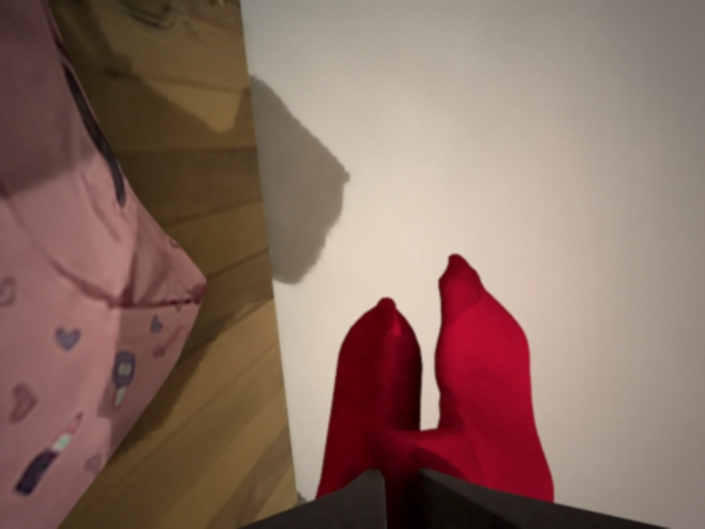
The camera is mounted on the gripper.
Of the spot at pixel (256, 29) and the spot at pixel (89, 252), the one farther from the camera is the spot at pixel (256, 29).
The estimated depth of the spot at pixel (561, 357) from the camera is 420 millimeters.
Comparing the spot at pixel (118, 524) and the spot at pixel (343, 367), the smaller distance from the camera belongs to the spot at pixel (343, 367).
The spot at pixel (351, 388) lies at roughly 227 millimeters from the camera.
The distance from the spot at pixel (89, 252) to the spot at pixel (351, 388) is 131 millimeters.
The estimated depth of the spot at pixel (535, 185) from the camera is 392 millimeters.
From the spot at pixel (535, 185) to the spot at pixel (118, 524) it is 381 millimeters.
